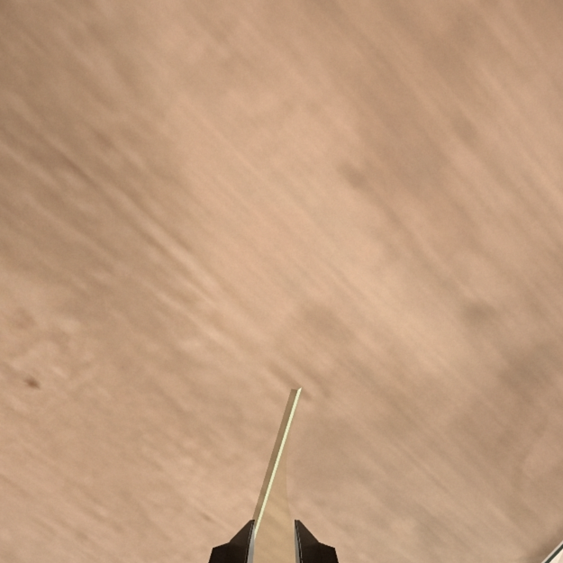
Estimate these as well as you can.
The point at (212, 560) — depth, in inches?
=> 4.8 inches
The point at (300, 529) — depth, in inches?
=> 5.8 inches
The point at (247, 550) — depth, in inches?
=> 5.0 inches
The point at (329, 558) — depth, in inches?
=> 4.8 inches
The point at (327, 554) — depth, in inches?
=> 4.9 inches
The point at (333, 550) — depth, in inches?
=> 5.0 inches
